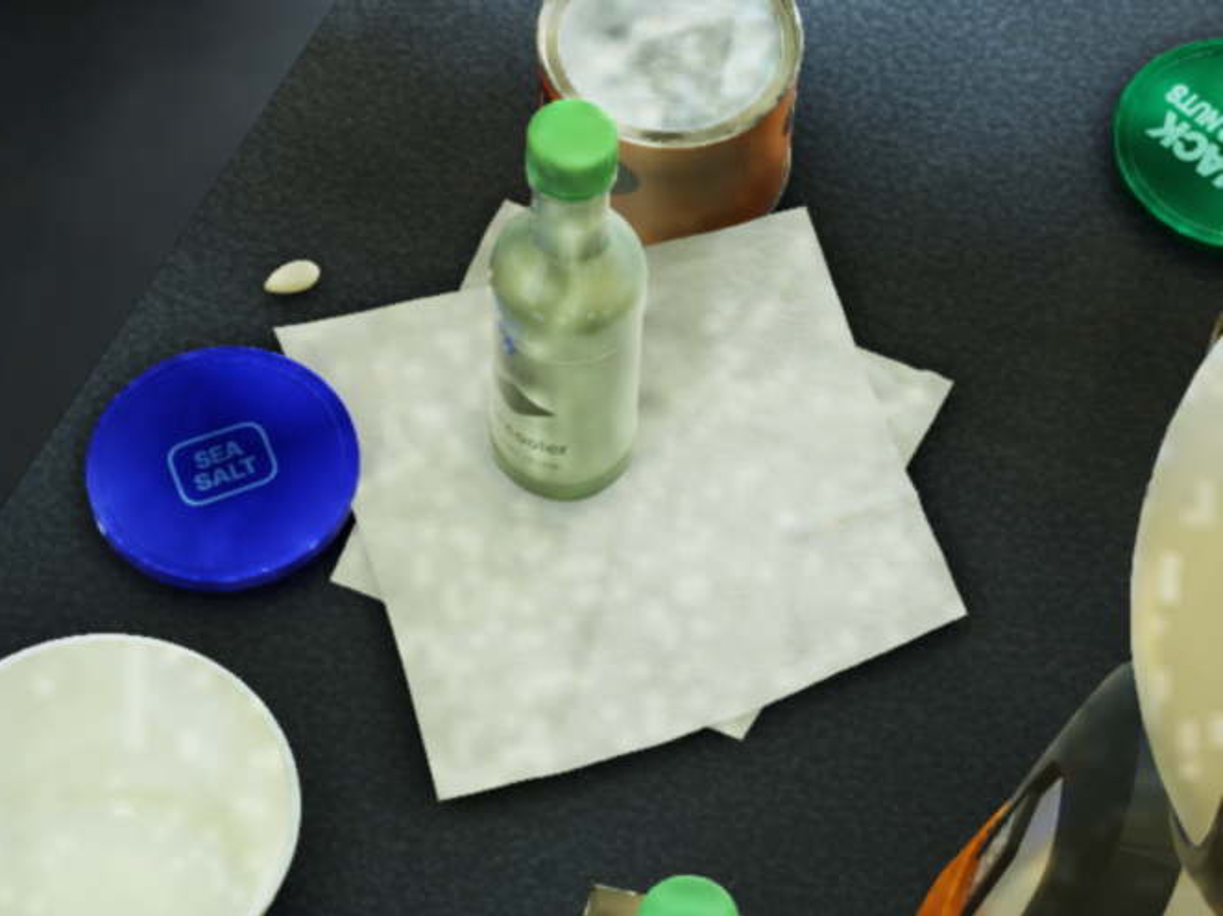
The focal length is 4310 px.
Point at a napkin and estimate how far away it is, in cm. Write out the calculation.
Location: (739, 495)
Edges: (373, 568), (873, 393)
Size in pixels = sqrt((873 - 373)**2 + (568 - 393)**2) = 530 px
Physical size ~ 16.9 cm
Distance = focal length * physical size / size in pixels = 4310 * 16.9 / 530 = 137.4 cm
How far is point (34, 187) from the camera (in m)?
1.754
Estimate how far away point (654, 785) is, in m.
1.305
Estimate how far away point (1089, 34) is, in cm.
145.2
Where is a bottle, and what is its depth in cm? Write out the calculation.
Location: (553, 427)
Edges: (491, 337), (641, 337)
Size in pixels = 641 - 491 = 150 px
Physical size ~ 4.5 cm
Distance = focal length * physical size / size in pixels = 4310 * 4.5 / 150 = 129.3 cm
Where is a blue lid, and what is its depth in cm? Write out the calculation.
Location: (181, 499)
Edges: (84, 469), (360, 469)
Size in pixels = 360 - 84 = 276 px
Physical size ~ 8.7 cm
Distance = focal length * physical size / size in pixels = 4310 * 8.7 / 276 = 135.9 cm
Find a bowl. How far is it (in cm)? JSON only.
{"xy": [137, 819], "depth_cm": 128.7}
